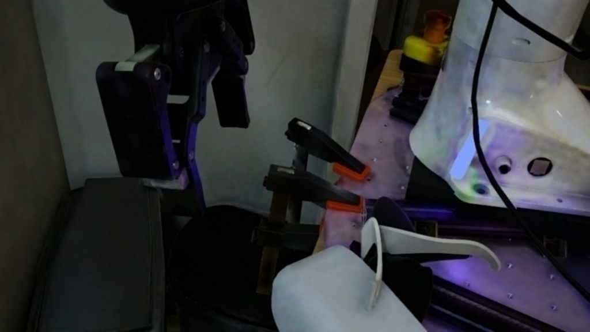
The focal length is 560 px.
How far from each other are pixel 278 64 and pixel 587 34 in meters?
1.115

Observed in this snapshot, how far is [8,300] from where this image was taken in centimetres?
98.9

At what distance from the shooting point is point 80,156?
1296 millimetres

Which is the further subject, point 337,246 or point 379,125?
point 379,125

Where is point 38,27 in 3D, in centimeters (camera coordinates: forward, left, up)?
(109.9, 50.2, 27.1)

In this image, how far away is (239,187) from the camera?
1398mm

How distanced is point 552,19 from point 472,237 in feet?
0.756

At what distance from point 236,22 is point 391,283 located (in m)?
0.227

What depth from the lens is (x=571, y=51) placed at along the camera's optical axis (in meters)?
0.253

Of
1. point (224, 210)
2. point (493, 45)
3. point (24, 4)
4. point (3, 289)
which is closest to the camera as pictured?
point (493, 45)

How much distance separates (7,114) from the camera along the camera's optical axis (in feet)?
3.179

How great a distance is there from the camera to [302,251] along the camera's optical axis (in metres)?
1.272

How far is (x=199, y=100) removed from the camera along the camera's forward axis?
11.40 inches

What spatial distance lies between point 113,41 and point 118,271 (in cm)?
45.8

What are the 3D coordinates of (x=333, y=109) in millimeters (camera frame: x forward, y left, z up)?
(1282, -89, 129)

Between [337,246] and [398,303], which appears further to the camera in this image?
[337,246]

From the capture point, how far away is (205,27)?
0.309 metres
